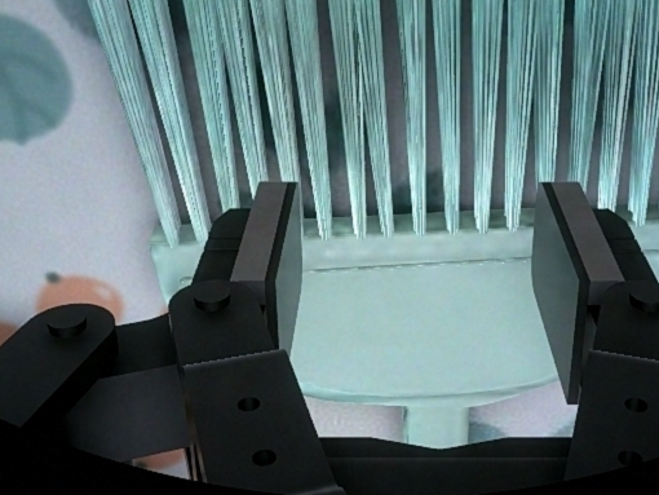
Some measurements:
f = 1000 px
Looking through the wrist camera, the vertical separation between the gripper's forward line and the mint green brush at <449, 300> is 3.4 cm down.
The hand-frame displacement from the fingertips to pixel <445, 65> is 0.6 cm right, 2.3 cm up and 2.9 cm forward.
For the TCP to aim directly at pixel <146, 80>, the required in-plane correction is 5.5 cm left and 1.7 cm up.
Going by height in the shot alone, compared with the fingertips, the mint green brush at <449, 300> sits lower.
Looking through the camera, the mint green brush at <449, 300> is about 22.3 cm away.
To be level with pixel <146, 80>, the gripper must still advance 3.8 cm.
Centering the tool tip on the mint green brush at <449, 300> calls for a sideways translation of 0.9 cm right.
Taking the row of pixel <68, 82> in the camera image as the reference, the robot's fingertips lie below it.
